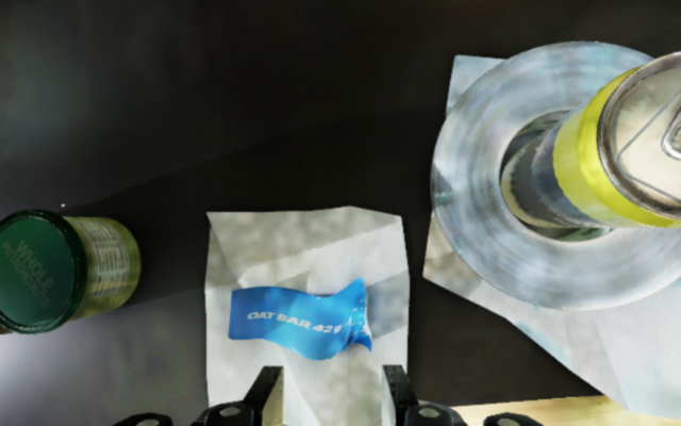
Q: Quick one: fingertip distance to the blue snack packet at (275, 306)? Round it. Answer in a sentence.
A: The distance separating the blue snack packet from the fingertips is 6 inches.
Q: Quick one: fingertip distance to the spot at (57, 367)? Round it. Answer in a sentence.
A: The distance separating the spot at (57, 367) from the fingertips is 13 inches.
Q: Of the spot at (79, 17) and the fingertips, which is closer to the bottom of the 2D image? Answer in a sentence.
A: The fingertips are nearer the bottom of the 2D image than the spot at (79, 17).
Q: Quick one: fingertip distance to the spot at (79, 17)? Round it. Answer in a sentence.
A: The distance separating the spot at (79, 17) from the fingertips is 16 inches.
